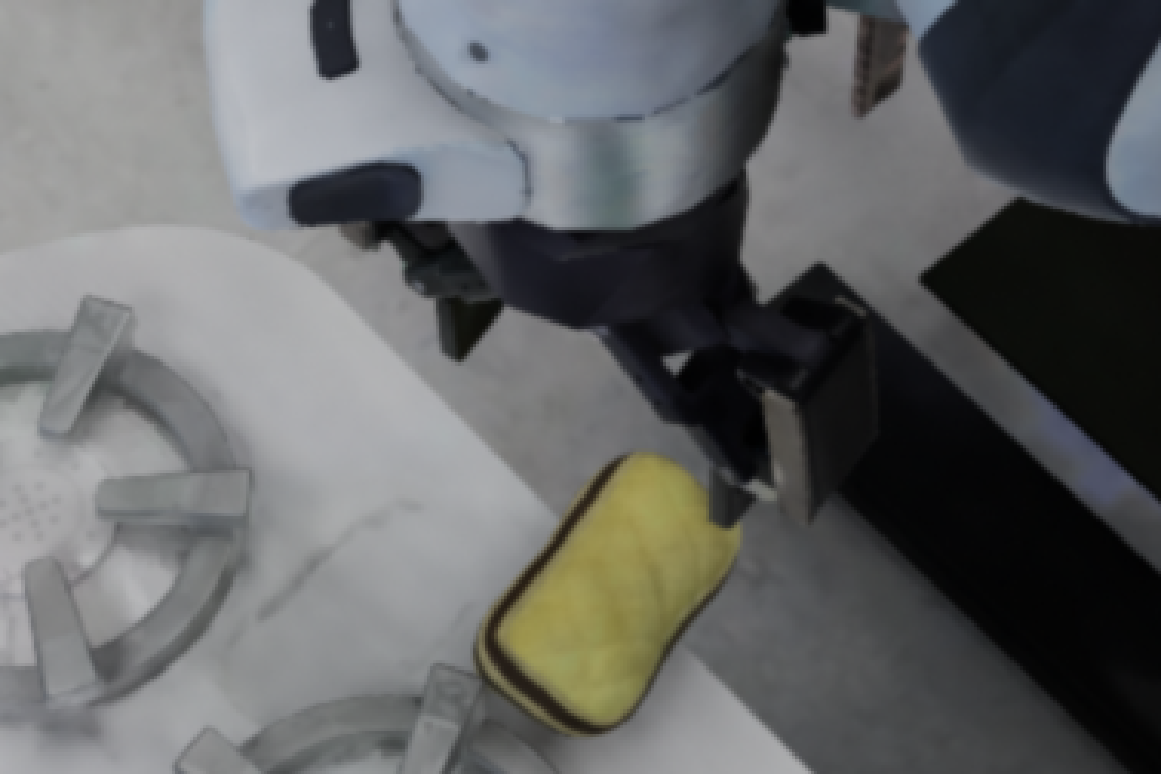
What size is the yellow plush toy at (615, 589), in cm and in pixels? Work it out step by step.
Real size ≈ 8.6 cm
Edges: (523, 712), (697, 482)
Size in the image = √((697 - 523)² + (712 - 482)²) = 288 px
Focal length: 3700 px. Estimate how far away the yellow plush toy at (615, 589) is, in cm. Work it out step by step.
Depth = focal length · real size / size in the image = 3700 · 8.6 / 288 = 110.5 cm
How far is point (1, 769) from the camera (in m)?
1.115
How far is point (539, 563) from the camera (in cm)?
108.5
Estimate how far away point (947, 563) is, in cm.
158.2
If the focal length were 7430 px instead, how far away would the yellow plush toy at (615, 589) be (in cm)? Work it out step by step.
Depth = focal length · real size / size in the image = 7430 · 8.6 / 288 = 221.9 cm
